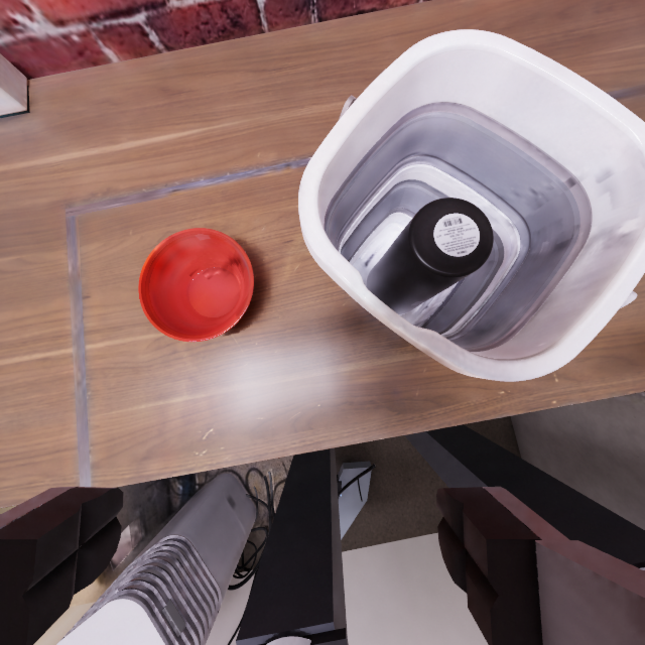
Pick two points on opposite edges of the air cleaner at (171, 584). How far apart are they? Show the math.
True size ≈ 33.2 cm
Edge pixels: (138, 554), (213, 623)
Apparent size = √((213 − 138)² + (623 − 554)²) = 102 px
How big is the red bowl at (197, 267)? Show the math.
True size ≈ 16.2 cm
Edge pixels: (196, 227), (196, 341)
Apparent size = 341 − 227 = 114 px
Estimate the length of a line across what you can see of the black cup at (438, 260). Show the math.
True size ≈ 6.7 cm
Edge pixels: (401, 231), (461, 279)
Apparent size = √((461 − 401)² + (279 − 231)²) = 77 px
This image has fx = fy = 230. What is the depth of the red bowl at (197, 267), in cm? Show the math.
Depth = focal length × true size ÷ apparent size = 230 × 16.2 ÷ 114 = 32.7 cm
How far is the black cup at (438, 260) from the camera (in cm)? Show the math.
Depth = focal length × true size ÷ apparent size = 230 × 6.7 ÷ 77 = 20.0 cm
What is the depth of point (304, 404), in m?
0.346
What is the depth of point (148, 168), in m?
0.393
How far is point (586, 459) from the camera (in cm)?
83.4
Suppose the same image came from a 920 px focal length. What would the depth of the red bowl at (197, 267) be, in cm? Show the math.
Depth = focal length × true size ÷ apparent size = 920 × 16.2 ÷ 114 = 130.7 cm
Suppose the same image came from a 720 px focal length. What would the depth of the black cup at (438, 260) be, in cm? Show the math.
Depth = focal length × true size ÷ apparent size = 720 × 6.7 ÷ 77 = 62.6 cm
